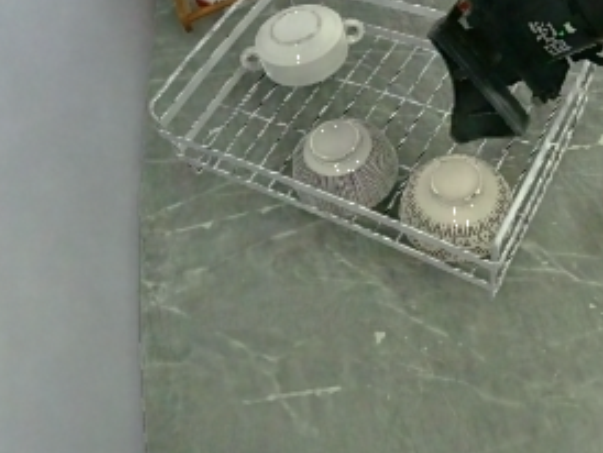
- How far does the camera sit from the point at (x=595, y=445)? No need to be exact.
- The camera depth at the point at (x=595, y=445) is 0.47 m.
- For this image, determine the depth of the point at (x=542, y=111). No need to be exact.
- The point at (x=542, y=111) appears at a camera distance of 0.65 m.
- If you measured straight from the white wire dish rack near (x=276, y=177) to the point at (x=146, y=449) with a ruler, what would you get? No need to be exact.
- The distance separating the white wire dish rack near (x=276, y=177) and the point at (x=146, y=449) is roughly 0.33 m.
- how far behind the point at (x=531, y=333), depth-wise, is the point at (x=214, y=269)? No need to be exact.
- Compared with the point at (x=531, y=333), the point at (x=214, y=269) is farther from the lens by 0.13 m.
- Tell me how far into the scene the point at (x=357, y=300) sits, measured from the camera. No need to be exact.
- The estimated depth of the point at (x=357, y=300) from the camera is 0.60 m.
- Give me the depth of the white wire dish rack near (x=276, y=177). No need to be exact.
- The distance from the camera to the white wire dish rack near (x=276, y=177) comes out to 0.57 m.
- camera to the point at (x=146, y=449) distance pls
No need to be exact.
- The z-distance from the camera to the point at (x=146, y=449) is 0.60 m.
